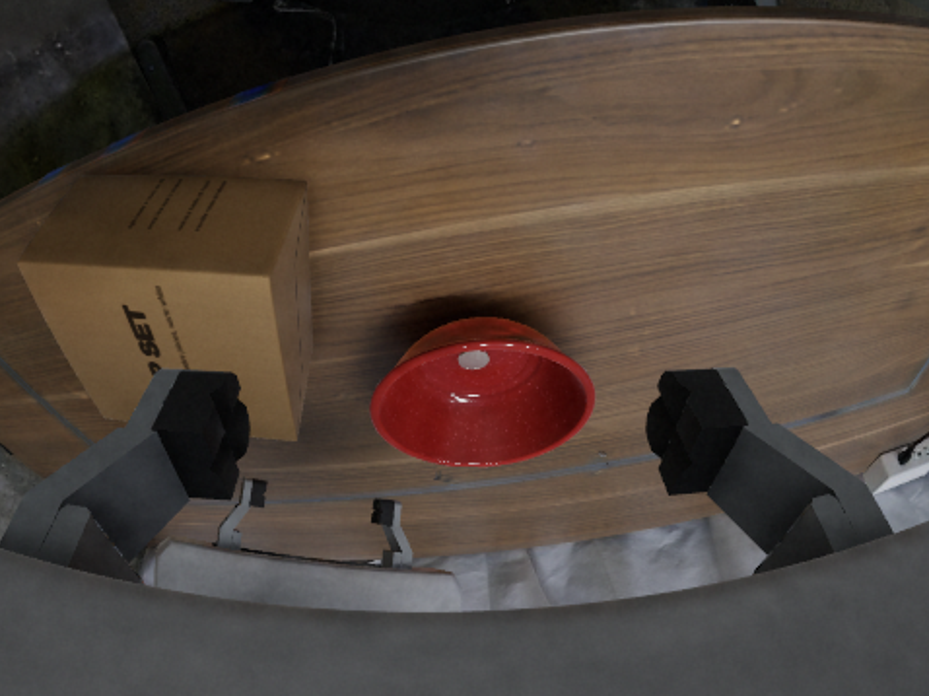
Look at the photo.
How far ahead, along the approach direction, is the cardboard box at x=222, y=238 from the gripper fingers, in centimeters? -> 15.7 cm ahead.
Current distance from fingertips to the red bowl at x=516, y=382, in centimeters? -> 34.5 cm in a straight line.
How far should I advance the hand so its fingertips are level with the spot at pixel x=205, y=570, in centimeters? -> I'd say 6.3 cm.
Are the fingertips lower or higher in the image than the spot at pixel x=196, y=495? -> In the image, the fingertips appear higher than the spot at pixel x=196, y=495.
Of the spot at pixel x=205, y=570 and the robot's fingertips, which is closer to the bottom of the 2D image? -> The spot at pixel x=205, y=570 is nearer the bottom of the 2D image than the robot's fingertips.
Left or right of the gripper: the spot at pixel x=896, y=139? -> Right, no doubt.
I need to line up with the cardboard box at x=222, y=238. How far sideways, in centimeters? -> Something like 10.7 cm left.
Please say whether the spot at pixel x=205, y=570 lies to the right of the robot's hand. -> no
